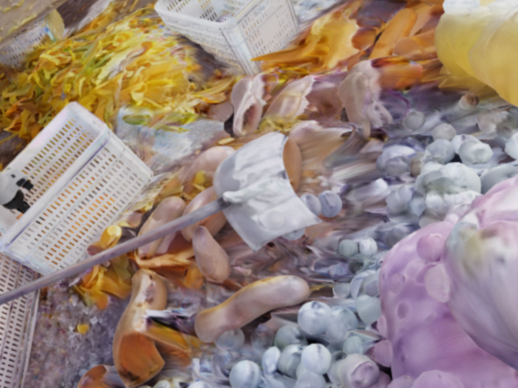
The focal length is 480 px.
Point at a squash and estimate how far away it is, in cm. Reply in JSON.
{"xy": [281, 293], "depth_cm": 130.2}
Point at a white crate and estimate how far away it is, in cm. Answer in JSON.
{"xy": [131, 164], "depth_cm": 164.0}
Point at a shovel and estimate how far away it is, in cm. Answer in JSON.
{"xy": [266, 179], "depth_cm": 139.9}
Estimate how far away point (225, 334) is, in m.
1.329
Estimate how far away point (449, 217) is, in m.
1.181
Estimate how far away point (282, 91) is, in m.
1.775
